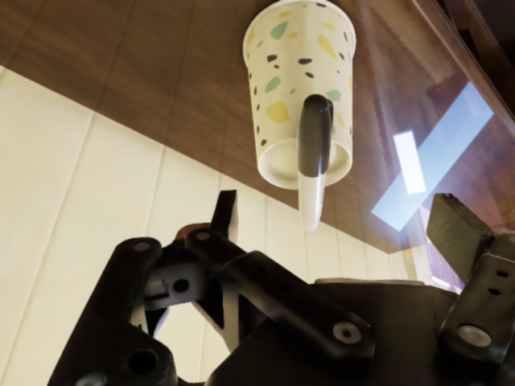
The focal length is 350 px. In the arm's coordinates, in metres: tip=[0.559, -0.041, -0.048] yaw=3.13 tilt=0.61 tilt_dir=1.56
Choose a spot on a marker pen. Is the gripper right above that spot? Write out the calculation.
Marker pen: at (313, 204)
Going straight down, the gripper lands at: (324, 154)
Gap right in the picture ~ 0.001 m
Gap up in the picture ~ -0.055 m
Picture right, in the arm's axes = (cos(yaw), sin(yaw)) = (cos(3.13), sin(3.13)) = (-1.000, 0.012)
Picture up, in the arm's axes = (-sin(yaw), cos(yaw)) = (-0.012, -1.000)
Move = gap right * picture right + gap up * picture up = 0.001 * (-1.000, 0.012) + (-0.055) * (-0.012, -1.000) = (0.000, 0.055) m
New position = tip + move = (0.559, -0.041) + (0.000, 0.055) = (0.559, 0.014) m
Length of the move = sqrt(0.000**2 + 0.055**2) = 0.055 m
Lined up (within 0.02 m)? 0.055 >= 0.02, so no
